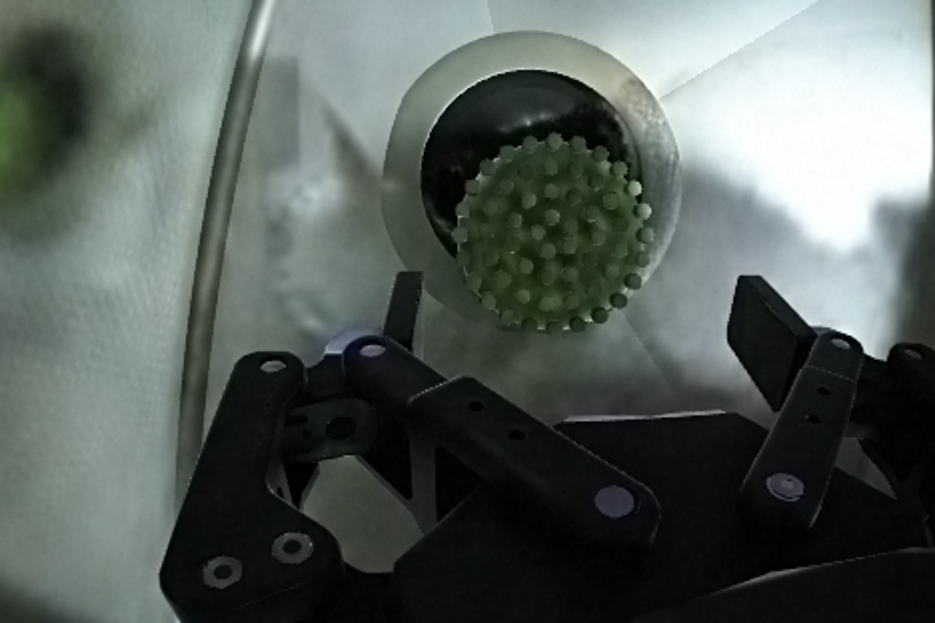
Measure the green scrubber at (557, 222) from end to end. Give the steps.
True size ≈ 6.1 cm
Endpoints: (516, 323), (588, 150)
Size in the image = √((588 − 516)² + (323 − 150)²) = 187 px
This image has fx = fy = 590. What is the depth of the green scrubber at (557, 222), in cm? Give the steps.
Depth = focal length × true size / size in the image = 590 × 6.1 / 187 = 19.2 cm
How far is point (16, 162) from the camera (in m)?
0.106
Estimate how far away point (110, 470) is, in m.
0.164
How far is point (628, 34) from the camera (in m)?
0.216
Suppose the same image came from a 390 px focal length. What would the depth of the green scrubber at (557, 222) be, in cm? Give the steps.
Depth = focal length × true size / size in the image = 390 × 6.1 / 187 = 12.7 cm
